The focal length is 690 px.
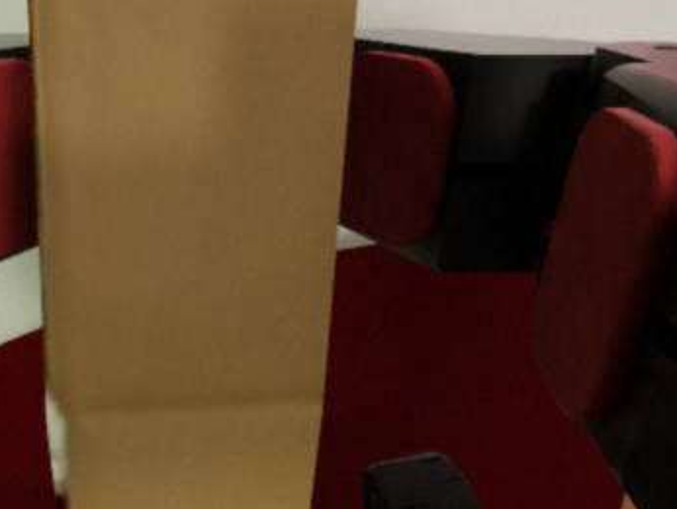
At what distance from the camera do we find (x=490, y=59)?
123 millimetres

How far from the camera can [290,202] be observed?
0.134 m

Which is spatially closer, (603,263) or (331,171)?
(603,263)

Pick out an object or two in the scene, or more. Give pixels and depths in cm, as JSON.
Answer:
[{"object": "long brown cardboard container", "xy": [204, 367], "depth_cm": 13.4}]

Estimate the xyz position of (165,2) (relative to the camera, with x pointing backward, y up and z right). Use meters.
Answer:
(-0.119, 0.043, -0.030)

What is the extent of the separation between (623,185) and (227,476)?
9.5 cm

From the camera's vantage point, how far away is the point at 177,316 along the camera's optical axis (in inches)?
5.12

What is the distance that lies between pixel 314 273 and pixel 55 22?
0.066m

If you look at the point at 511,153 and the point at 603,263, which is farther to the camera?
the point at 511,153

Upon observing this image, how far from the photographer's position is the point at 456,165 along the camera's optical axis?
0.456ft

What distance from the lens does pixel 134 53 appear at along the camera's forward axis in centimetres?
11.8

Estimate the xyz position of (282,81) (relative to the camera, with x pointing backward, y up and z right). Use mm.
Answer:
(-129, 31, -11)

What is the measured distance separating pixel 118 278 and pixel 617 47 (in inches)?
3.47

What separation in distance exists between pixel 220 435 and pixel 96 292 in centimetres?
4.0

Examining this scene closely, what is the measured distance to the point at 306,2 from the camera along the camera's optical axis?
128mm

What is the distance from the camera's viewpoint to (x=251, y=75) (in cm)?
12.7

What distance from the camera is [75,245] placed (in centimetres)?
12.0
